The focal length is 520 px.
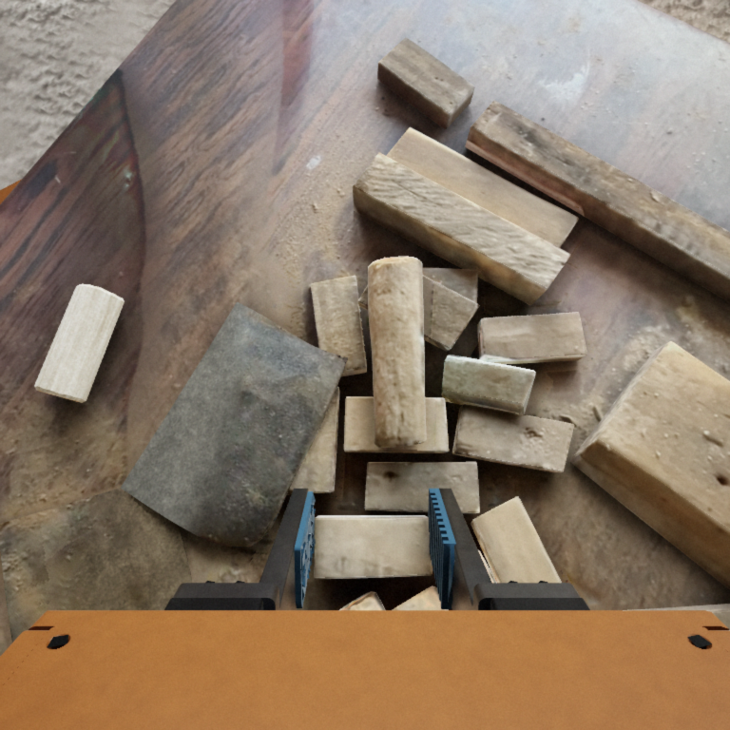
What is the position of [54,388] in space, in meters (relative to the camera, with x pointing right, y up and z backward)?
(-0.129, -0.010, -0.217)

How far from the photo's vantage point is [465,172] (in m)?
0.25

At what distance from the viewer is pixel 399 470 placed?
0.22m

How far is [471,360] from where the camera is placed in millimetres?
229

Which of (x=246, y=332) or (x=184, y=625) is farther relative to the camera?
(x=246, y=332)

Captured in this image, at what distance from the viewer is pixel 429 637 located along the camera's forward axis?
0.11m

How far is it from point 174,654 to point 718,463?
0.21 meters

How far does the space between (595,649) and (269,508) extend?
0.458 ft

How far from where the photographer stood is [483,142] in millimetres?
253

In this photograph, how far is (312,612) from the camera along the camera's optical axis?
0.396ft

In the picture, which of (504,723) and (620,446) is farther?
(620,446)

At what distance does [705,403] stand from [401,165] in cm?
16.7

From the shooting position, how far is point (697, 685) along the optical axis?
0.10m

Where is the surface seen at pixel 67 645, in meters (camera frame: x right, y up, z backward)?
(-0.063, -0.060, -0.110)

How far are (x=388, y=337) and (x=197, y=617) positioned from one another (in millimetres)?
118

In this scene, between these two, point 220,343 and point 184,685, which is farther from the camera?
point 220,343

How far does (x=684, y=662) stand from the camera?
0.347 feet
